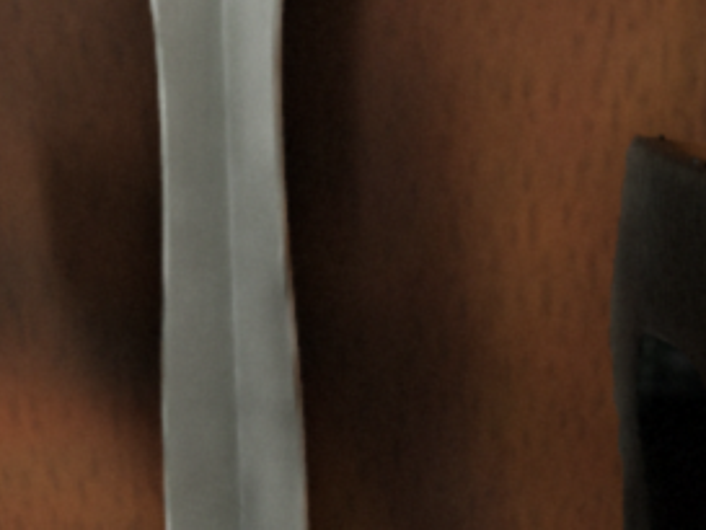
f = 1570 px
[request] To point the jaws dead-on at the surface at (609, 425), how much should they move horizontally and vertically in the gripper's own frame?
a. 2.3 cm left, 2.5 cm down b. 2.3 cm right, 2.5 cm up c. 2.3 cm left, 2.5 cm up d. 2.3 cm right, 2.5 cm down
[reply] d
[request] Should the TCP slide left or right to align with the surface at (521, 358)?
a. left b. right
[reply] b
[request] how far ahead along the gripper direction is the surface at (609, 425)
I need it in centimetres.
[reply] 1.6 cm
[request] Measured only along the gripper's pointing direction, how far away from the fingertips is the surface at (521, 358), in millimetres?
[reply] 16 mm
